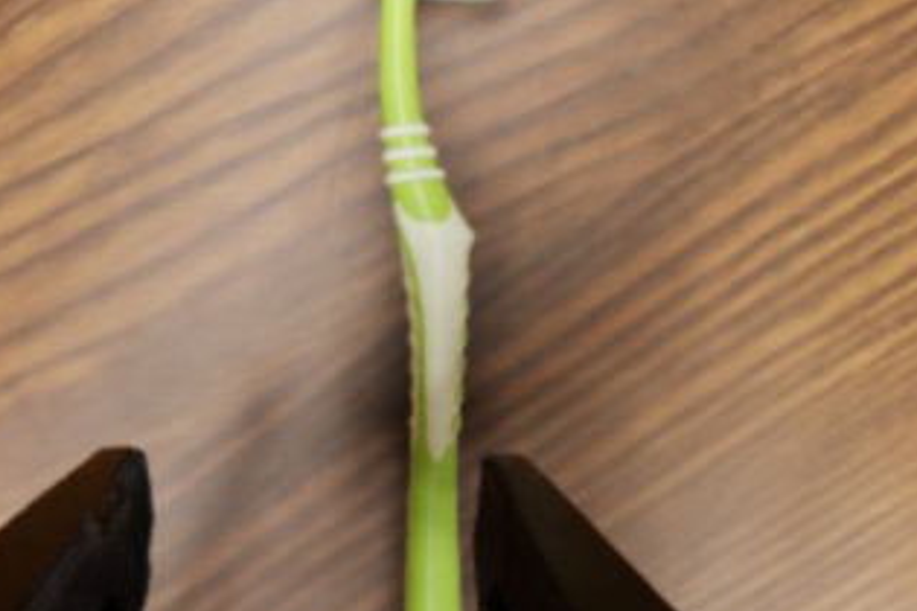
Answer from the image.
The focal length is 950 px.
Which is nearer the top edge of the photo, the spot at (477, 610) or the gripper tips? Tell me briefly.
The gripper tips are nearer the top of the photo than the spot at (477, 610).
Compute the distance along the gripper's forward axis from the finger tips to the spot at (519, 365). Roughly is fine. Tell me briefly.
I'd say 5 cm.
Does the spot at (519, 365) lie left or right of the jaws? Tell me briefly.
Should be right.
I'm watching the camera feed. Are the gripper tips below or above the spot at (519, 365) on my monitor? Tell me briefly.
The gripper tips appear below the spot at (519, 365) in the picture.
